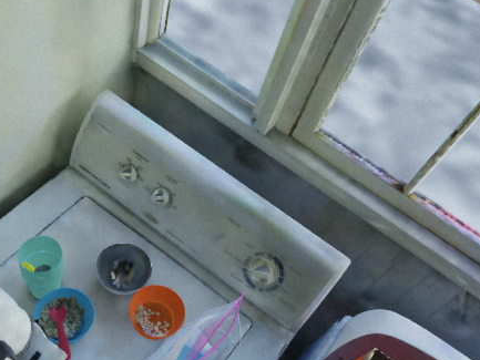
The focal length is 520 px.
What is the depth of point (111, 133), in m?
1.22
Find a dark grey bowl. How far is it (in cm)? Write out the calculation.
Position in the image: (130, 270)
Edge pixels: (95, 268), (151, 268)
Size in pixels = 151 - 95 = 56 px
Physical size: about 12.3 cm
Depth = focal length * physical size / size in pixels = 520 * 12.3 / 56 = 114.2 cm
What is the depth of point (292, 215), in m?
1.40
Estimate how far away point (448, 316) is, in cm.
128.2
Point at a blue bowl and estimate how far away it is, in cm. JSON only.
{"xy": [46, 299], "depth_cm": 108.6}
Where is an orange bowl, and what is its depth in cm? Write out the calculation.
Position in the image: (172, 305)
Edge pixels: (144, 287), (168, 335)
Size in pixels = sqrt((168 - 144)^2 + (335 - 287)^2) = 54 px
Physical size: about 11.6 cm
Depth = focal length * physical size / size in pixels = 520 * 11.6 / 54 = 111.7 cm
